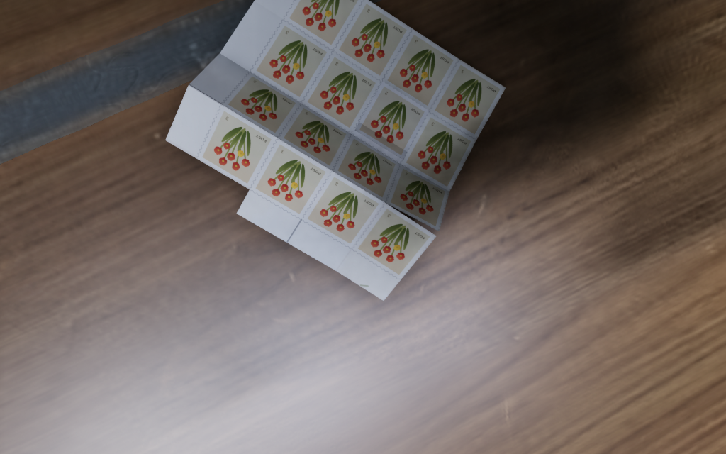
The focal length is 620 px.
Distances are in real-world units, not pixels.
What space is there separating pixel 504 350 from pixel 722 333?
10.0cm

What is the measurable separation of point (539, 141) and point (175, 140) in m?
0.145

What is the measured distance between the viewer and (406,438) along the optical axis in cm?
25.0

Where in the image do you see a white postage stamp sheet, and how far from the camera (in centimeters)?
[268,93], 22.9 centimeters

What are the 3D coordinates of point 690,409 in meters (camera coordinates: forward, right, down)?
(0.269, 0.142, 0.079)

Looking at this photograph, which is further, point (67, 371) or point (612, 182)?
point (612, 182)

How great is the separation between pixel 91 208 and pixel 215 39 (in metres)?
0.079

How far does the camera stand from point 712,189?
26.9 centimetres

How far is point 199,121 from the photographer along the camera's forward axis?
0.716ft

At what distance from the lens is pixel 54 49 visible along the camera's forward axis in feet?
0.749

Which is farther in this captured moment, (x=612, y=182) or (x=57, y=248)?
(x=612, y=182)

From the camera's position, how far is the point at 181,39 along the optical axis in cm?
23.5

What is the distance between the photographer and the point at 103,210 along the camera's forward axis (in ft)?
0.759

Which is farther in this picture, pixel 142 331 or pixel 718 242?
pixel 718 242

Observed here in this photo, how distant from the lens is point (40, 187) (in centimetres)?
22.8

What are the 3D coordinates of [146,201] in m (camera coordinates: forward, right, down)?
(0.234, -0.082, -0.009)

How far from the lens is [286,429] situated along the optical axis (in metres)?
0.243

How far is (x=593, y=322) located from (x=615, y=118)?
3.41 inches
